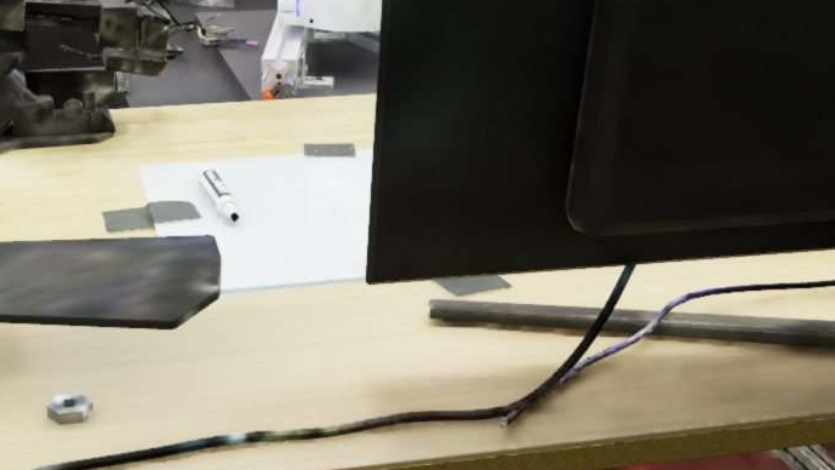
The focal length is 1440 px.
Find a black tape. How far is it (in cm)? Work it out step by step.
Location: (158, 213)
Edges: (104, 223), (195, 206)
Apparent size = sqrt((195 - 104)^2 + (223 - 206)^2) = 93 px
True size: about 7.8 cm
Distance from the camera = focal length * true size / apparent size = 1440 * 7.8 / 93 = 120.8 cm
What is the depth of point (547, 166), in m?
0.88
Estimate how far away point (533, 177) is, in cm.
88.3
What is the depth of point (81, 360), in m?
0.96
